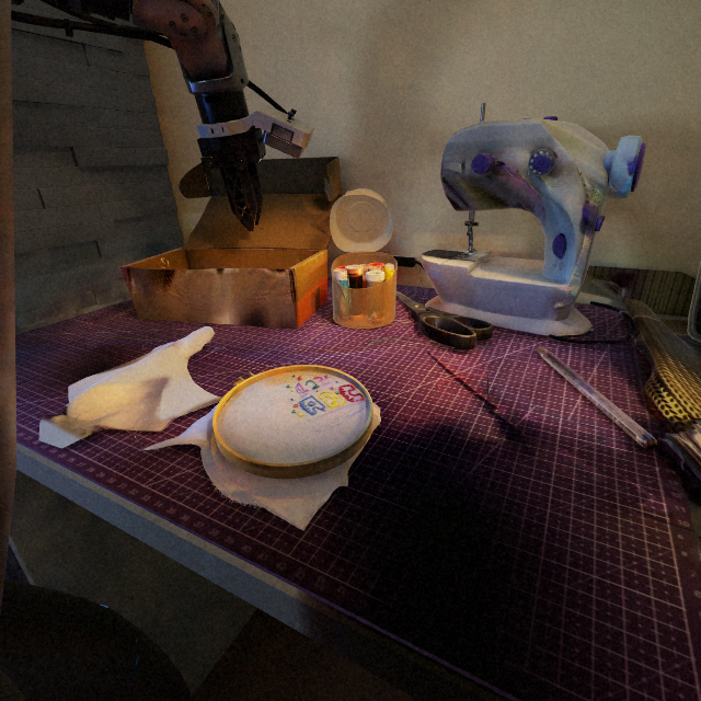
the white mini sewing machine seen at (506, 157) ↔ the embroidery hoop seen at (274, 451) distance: 31.6 cm.
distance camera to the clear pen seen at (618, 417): 26.3 cm.
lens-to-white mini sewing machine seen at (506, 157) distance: 36.1 cm.
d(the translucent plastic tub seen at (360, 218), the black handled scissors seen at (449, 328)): 17.5 cm.
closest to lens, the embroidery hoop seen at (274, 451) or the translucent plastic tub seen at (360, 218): The embroidery hoop.
